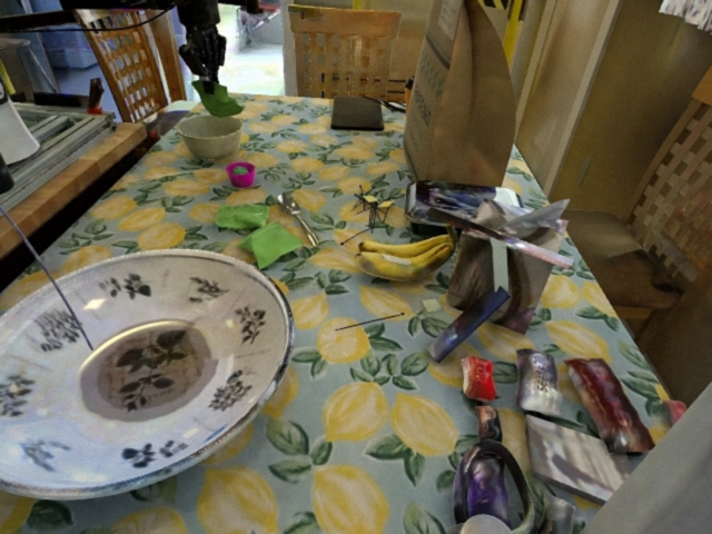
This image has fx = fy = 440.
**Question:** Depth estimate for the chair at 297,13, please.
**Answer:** 163.1 cm

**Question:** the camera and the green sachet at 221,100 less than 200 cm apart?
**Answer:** Yes

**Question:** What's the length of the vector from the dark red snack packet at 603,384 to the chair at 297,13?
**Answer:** 163.8 cm

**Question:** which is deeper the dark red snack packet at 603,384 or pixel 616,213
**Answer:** Pixel 616,213

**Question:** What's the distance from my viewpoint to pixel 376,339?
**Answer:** 59.1 cm

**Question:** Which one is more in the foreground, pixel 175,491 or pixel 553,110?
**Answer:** Pixel 175,491

